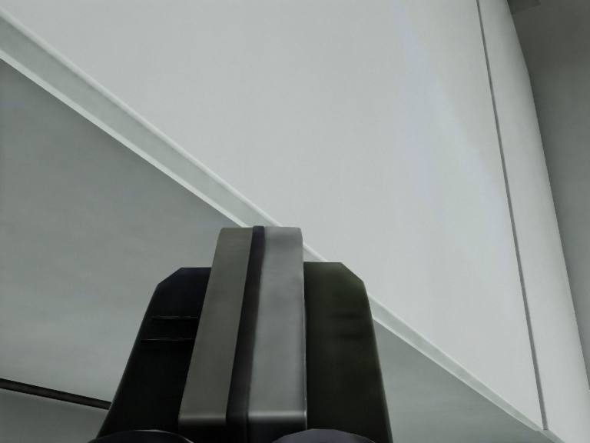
The surface at (x=169, y=87) closer than 20 centimetres to the lens?
yes
If I'm looking through this camera, how far away is the surface at (x=94, y=433)?
45.3 centimetres
Does the surface at (x=372, y=196) lie farther from the camera than the surface at (x=115, y=169)?
yes
Based on this photo, what's the distance between the surface at (x=94, y=433) and the surface at (x=154, y=203)?
33.6 centimetres
From where the camera stands, is the surface at (x=154, y=203) or the surface at (x=402, y=119) closer?
the surface at (x=154, y=203)
Give me the range from the camera to the surface at (x=283, y=187).
14.3 centimetres
Measure how far the surface at (x=372, y=196) and the surface at (x=402, y=119) are from each other.
6.7 centimetres
What distance is there between the surface at (x=115, y=169) and the surface at (x=169, y=87)?
5.4 centimetres
